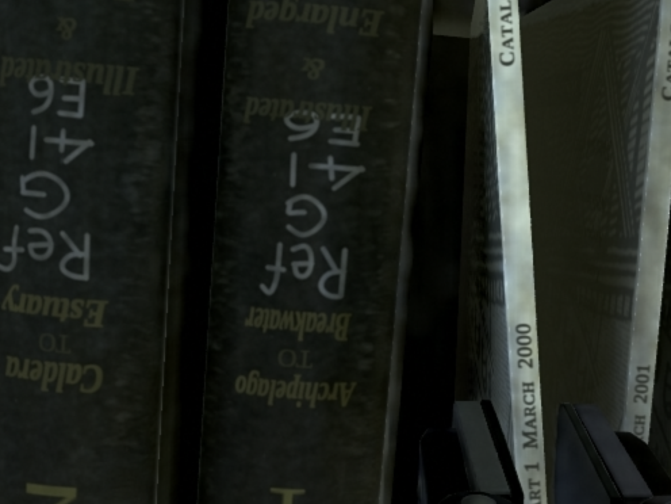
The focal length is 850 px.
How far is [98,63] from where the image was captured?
0.520 feet

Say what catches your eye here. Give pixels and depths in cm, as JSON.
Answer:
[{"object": "thin white book", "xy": [495, 202], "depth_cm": 18.0}, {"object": "black book", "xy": [279, 344], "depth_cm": 17.2}]

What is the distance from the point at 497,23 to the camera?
0.553ft

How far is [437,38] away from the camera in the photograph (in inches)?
15.20

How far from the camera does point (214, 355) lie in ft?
0.58

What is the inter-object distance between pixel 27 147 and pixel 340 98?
2.37 inches

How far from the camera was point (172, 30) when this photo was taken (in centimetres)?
16.0

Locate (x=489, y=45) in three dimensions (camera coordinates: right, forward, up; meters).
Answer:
(0.032, 0.173, 0.043)

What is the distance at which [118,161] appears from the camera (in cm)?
16.2

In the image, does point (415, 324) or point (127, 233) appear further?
point (415, 324)

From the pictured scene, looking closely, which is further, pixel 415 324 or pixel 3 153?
pixel 415 324

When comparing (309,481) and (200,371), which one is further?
(200,371)

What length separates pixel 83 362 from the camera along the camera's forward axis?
0.17 m

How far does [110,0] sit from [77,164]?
31 mm

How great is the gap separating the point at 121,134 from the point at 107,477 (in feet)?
0.22

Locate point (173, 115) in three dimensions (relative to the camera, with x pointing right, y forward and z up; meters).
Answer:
(-0.031, 0.164, 0.026)

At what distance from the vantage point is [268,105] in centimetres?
16.6

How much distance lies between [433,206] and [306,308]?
0.766 feet
